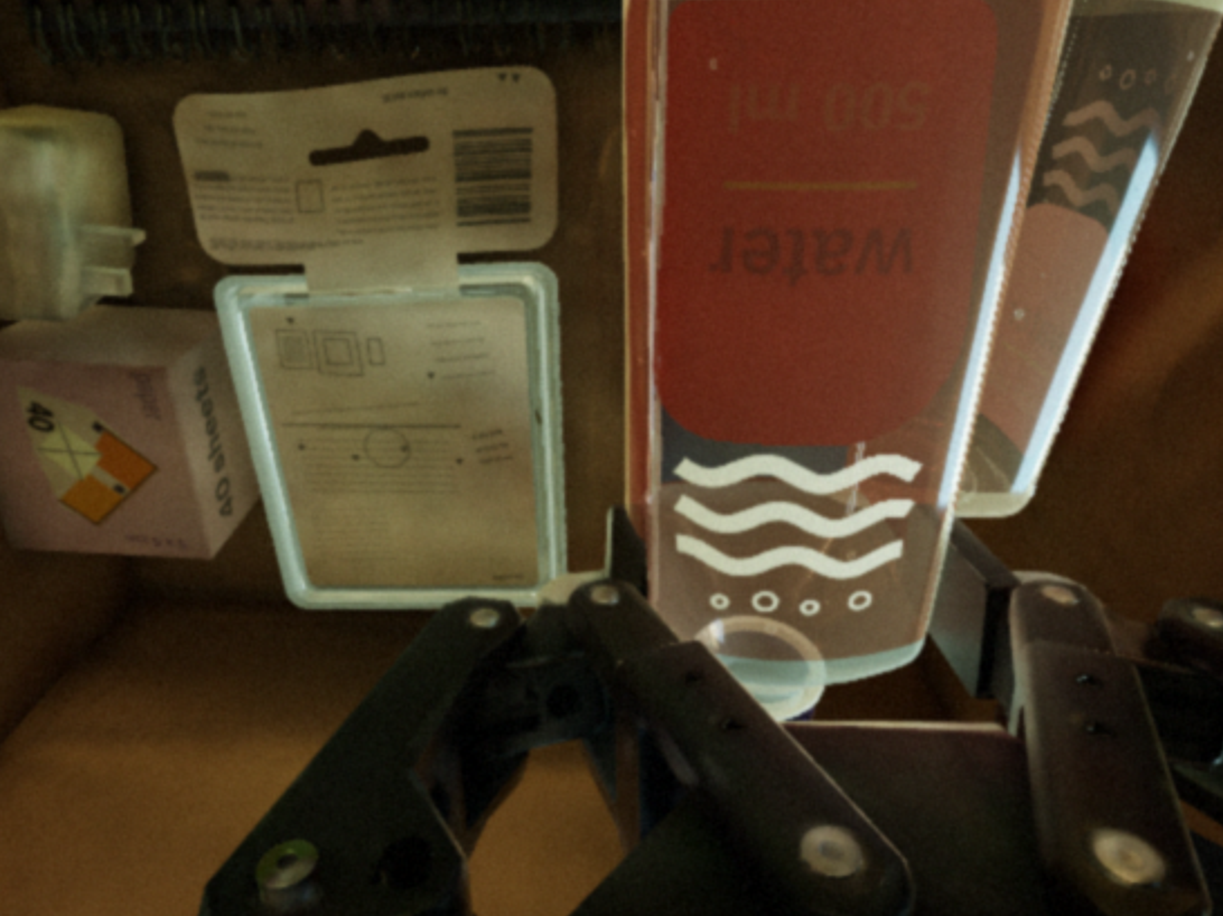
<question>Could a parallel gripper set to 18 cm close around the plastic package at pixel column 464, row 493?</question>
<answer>Yes.</answer>
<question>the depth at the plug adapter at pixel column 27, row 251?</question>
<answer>19.1 cm.</answer>
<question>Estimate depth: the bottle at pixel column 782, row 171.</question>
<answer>10.4 cm.</answer>
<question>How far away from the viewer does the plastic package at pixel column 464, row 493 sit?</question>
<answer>24.7 cm.</answer>
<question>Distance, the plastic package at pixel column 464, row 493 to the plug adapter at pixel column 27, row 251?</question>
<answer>13.1 cm.</answer>
